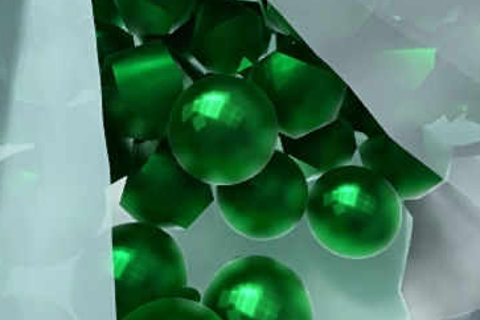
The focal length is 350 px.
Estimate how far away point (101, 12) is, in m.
0.178
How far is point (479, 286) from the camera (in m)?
0.157
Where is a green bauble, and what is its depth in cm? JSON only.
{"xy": [229, 138], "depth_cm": 10.5}
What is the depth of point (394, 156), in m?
0.146
